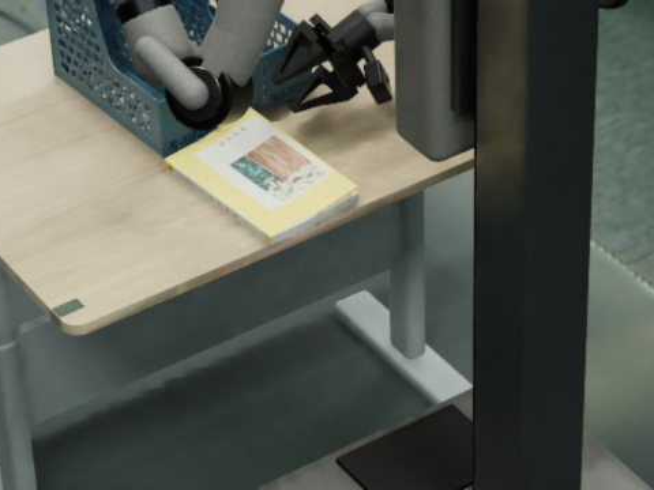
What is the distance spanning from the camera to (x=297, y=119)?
3710 mm

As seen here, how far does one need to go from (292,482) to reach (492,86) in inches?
32.45

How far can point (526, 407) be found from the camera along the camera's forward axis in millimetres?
3432

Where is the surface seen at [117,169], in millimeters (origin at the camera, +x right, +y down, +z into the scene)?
(-272, -98, 3631)

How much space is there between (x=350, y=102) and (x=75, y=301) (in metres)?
0.54

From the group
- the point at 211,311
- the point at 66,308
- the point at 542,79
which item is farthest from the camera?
the point at 211,311

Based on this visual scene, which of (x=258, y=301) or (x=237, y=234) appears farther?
(x=258, y=301)

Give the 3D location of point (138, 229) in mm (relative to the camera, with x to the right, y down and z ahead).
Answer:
(-239, -20, 3528)

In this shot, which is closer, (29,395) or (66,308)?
(66,308)

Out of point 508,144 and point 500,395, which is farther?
point 500,395

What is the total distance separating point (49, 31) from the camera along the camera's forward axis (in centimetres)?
376.3

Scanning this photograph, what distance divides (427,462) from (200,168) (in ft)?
1.78

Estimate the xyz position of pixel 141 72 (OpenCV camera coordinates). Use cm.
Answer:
(-21.7, -20.1, 324.9)

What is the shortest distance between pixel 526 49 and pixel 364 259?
1.05 m

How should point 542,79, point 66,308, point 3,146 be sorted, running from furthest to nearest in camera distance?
point 3,146 > point 66,308 > point 542,79

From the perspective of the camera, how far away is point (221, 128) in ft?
12.00

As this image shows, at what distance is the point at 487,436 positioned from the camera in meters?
3.53

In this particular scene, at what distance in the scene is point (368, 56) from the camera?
362.4cm

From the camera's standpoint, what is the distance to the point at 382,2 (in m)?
3.68

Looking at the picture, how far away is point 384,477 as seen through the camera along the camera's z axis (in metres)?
3.80

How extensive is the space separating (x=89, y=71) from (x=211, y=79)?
2.086 feet

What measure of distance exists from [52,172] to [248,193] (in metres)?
0.27

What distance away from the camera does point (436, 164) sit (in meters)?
3.62
